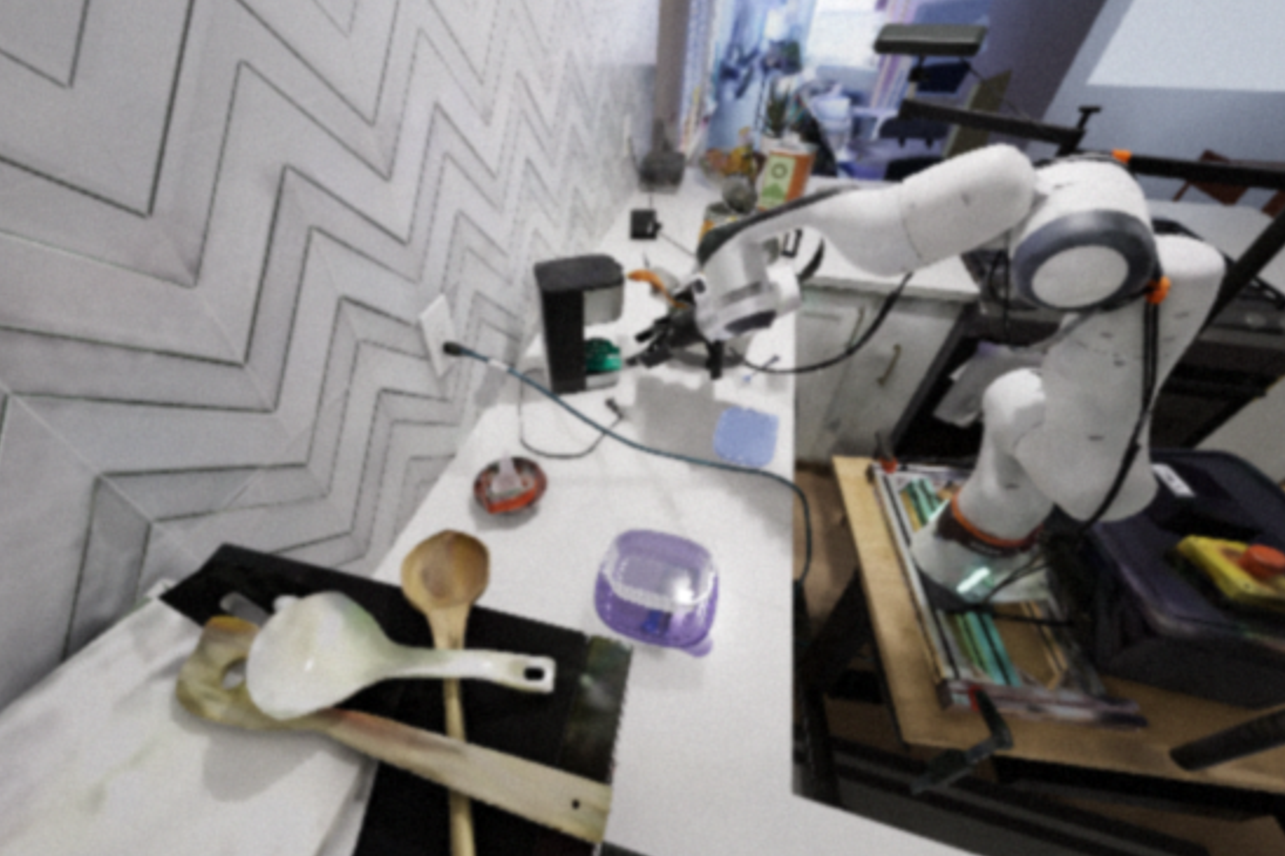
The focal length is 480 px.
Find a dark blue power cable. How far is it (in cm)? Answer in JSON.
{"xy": [491, 390], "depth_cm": 88.8}
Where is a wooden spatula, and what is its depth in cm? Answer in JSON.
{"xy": [505, 777], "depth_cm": 28.1}
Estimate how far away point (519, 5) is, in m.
0.87
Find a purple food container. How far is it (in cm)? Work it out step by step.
Pixel: (643, 620)
Opposite edges: (598, 613), (715, 615)
Size in the image = sqrt((715 - 598)**2 + (615 - 613)**2) = 117 px
True size ~ 15.8 cm
Distance = focal length * true size / size in the image = 480 * 15.8 / 117 = 64.8 cm
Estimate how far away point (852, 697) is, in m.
1.34
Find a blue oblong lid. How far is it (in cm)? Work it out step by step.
Pixel: (758, 439)
Opposite edges: (715, 429), (775, 444)
Size in the image = sqrt((775 - 715)**2 + (444 - 429)**2) = 62 px
True size ~ 11.9 cm
Distance = focal length * true size / size in the image = 480 * 11.9 / 62 = 92.1 cm
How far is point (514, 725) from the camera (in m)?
0.32
